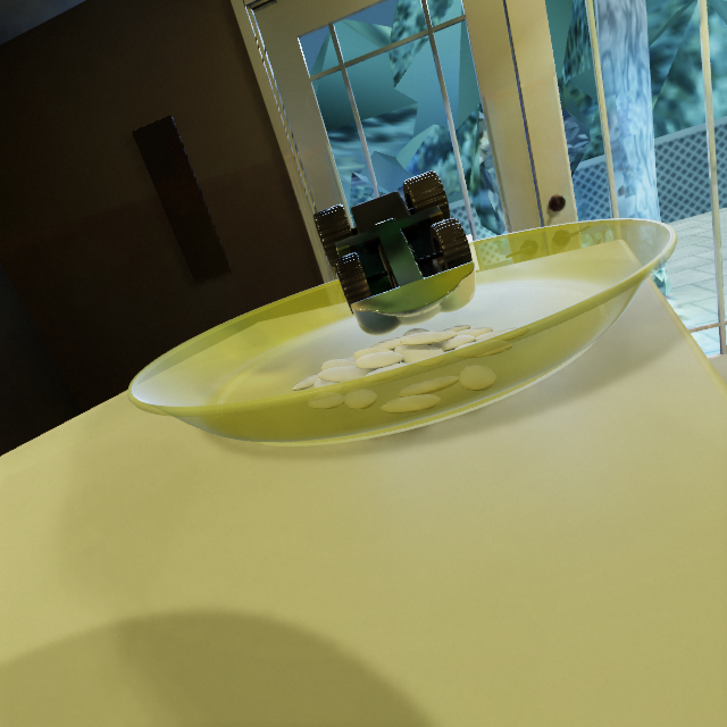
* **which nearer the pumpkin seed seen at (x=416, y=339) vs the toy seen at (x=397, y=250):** the pumpkin seed
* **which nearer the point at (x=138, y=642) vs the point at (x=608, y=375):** the point at (x=138, y=642)
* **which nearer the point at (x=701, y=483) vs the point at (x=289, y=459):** the point at (x=701, y=483)
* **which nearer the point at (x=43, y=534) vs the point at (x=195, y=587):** the point at (x=195, y=587)
